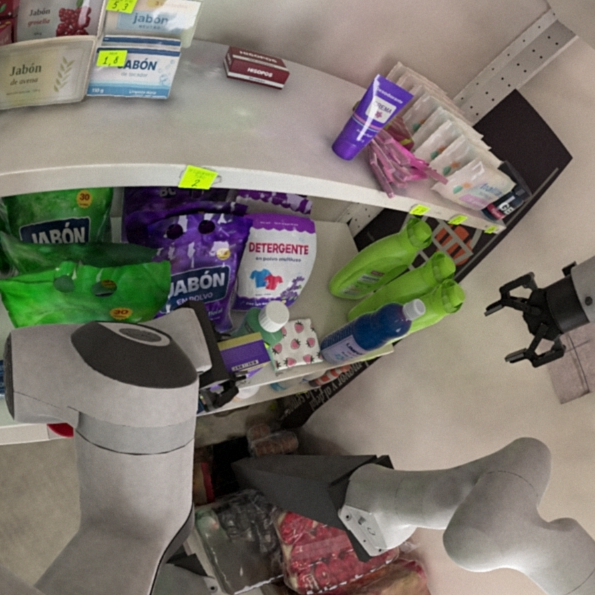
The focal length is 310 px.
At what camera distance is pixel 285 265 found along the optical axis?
2.066ft

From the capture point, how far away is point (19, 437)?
60.5 cm

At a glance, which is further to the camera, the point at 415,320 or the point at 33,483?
the point at 33,483

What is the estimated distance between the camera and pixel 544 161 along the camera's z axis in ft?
1.54

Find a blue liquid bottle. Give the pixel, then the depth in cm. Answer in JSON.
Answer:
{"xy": [339, 351], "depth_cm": 64.7}

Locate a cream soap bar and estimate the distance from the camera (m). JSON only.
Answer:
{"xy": [58, 65], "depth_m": 0.159}

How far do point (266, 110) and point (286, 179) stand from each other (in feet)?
0.35

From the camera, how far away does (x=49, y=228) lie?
0.38 metres

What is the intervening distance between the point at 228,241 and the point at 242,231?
0.096 feet

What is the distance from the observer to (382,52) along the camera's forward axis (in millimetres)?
425

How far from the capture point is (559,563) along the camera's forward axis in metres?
0.20

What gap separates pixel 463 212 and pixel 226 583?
1308mm

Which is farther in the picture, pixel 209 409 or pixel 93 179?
pixel 209 409

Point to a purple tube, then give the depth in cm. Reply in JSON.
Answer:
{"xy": [386, 105], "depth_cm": 26.6}

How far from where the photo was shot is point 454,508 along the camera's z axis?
14.98 inches

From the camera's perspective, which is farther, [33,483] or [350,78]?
[33,483]

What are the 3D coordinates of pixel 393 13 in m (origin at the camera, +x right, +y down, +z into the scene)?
(0.147, -0.466, 0.348)

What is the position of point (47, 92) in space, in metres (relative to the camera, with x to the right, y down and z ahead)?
(-0.217, -0.179, 0.170)

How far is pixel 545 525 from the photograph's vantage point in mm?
236

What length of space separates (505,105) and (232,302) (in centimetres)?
75.5
